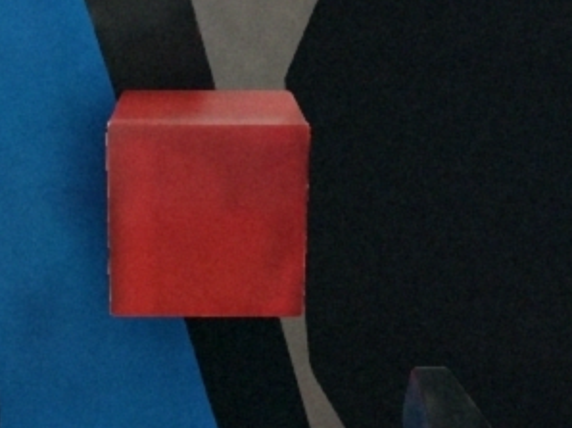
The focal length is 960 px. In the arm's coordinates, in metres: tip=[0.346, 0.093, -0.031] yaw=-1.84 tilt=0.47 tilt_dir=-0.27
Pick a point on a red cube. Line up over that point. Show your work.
Red cube: at (238, 237)
Going straight down, the gripper lands at: (201, 305)
Gap right in the image ≈ 0.005 m
Gap up in the image ≈ 0.011 m
Image right, in the arm's axes = (cos(yaw), sin(yaw)) = (cos(-1.84), sin(-1.84)) = (-0.266, -0.964)
Image up, in the arm's axes = (-sin(yaw), cos(yaw)) = (0.964, -0.266)
Move = gap right × image right + gap up × image up = 0.005 × (-0.266, -0.964) + 0.011 × (0.964, -0.266) = (0.009, -0.008) m
New position = tip + move = (0.346, 0.093) + (0.009, -0.008) = (0.355, 0.085) m
Length of the move = √(0.009² + (-0.008)²) = 0.012 m
Lined up already (within 0.02 m)? 0.012 < 0.02, so yes
